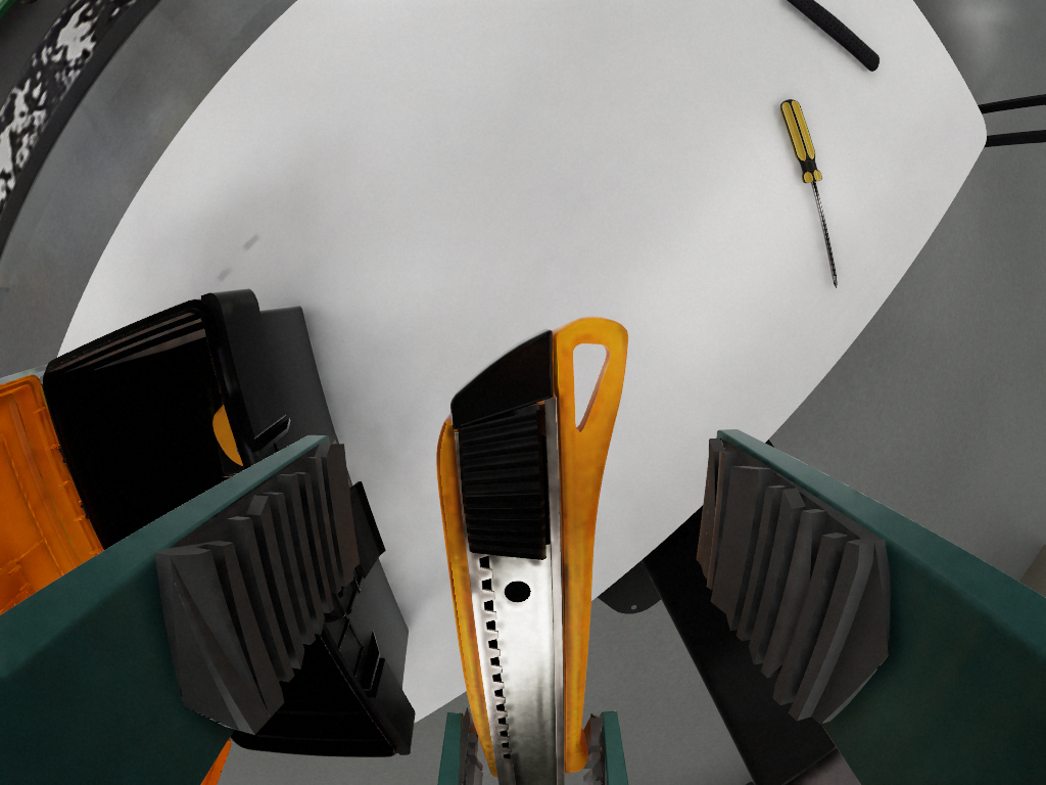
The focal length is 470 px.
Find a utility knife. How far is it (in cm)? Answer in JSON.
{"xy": [509, 610], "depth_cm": 9.2}
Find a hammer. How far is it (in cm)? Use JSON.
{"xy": [836, 33], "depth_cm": 29.2}
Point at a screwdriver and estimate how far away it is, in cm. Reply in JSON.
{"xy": [799, 140], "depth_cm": 32.2}
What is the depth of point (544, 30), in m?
0.301
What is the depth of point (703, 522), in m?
0.075
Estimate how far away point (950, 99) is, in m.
0.323
